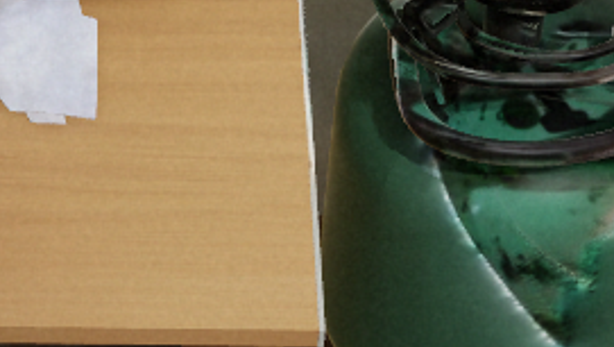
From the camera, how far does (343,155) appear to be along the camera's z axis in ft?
15.352

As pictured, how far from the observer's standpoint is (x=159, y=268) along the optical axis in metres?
4.265

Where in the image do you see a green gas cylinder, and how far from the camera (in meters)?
[452, 112], 4.619 meters

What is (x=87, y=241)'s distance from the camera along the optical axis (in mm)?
4279

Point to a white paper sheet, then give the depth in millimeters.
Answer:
(23, 51), 4405 millimeters

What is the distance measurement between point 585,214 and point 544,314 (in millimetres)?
108

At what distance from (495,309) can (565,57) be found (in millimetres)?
232

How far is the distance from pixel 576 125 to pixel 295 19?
0.288 metres

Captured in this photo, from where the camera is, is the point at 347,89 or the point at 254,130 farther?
the point at 347,89

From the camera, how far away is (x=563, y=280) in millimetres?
4641

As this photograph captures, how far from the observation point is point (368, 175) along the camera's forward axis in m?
4.644

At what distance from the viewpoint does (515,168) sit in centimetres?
459.6

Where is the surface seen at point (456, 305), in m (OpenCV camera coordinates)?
(0.121, 0.106, 4.667)

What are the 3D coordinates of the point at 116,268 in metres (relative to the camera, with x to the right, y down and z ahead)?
(-0.141, 0.070, 4.262)

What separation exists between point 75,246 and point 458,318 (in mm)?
503

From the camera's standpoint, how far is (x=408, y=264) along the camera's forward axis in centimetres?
466.2

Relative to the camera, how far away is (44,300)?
4236mm
